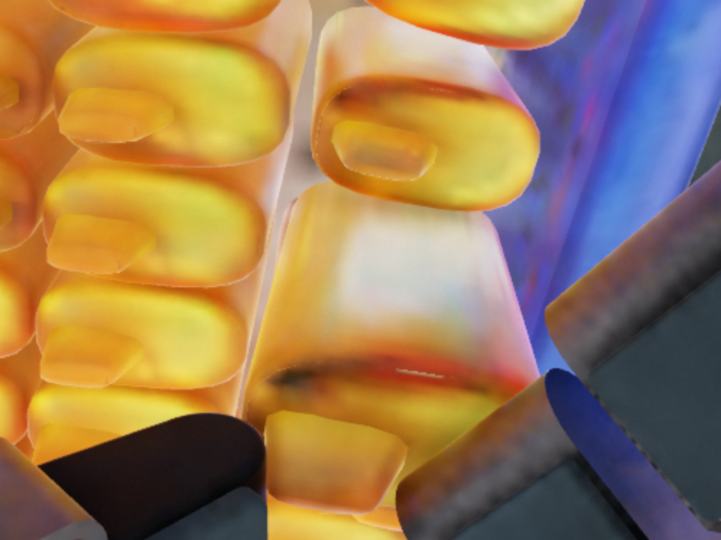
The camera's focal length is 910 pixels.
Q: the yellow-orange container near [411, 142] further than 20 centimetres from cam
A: No.
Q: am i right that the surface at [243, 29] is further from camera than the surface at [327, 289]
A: Yes.
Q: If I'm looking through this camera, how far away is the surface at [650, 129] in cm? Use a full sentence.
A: The camera is separated from the surface at [650, 129] by 15.6 centimetres.
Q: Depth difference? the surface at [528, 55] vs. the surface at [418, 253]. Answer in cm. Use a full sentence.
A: The camera's distance to the surface at [528, 55] is greater than its distance to the surface at [418, 253] by 5.1 centimetres.
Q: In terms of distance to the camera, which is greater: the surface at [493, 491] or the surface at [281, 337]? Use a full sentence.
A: Out of the surface at [493, 491] and the surface at [281, 337], the one further from the camera is the surface at [281, 337].
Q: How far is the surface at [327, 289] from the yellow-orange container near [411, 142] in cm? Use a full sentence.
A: Going straight from the surface at [327, 289] to the yellow-orange container near [411, 142] covers 3.6 centimetres.
